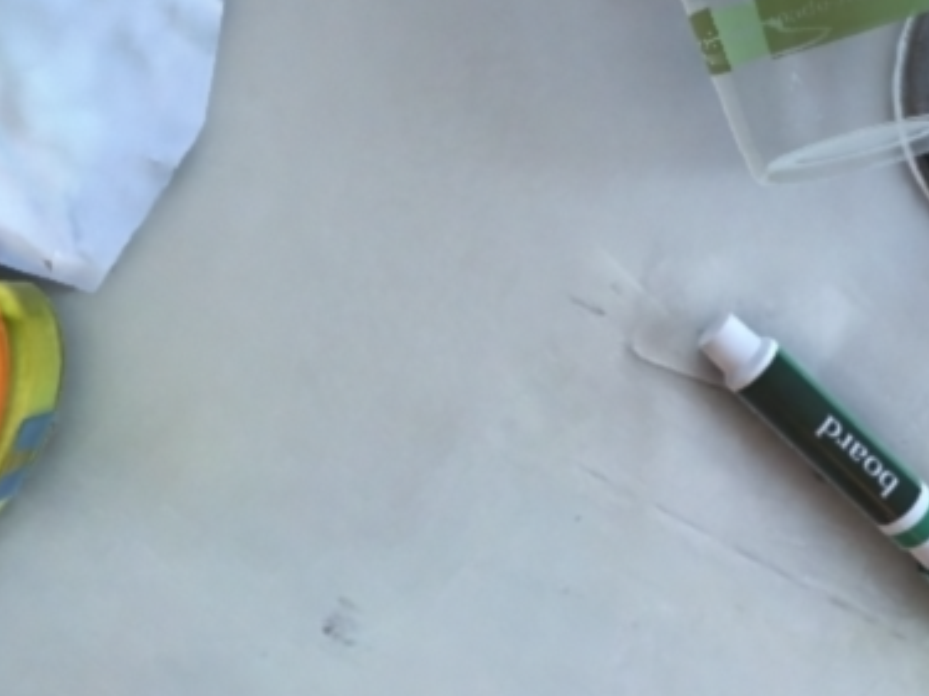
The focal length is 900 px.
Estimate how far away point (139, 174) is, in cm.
22.2
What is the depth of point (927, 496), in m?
0.244
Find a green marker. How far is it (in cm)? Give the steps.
Pixel: (764, 365)
Endpoints: (812, 463), (854, 418)
Size in the image = √((854 − 812)² + (463 − 418)²) = 62 px
True size ≈ 1.6 cm
Depth = focal length × true size ÷ size in the image = 900 × 1.6 ÷ 62 = 23.2 cm
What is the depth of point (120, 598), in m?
0.235
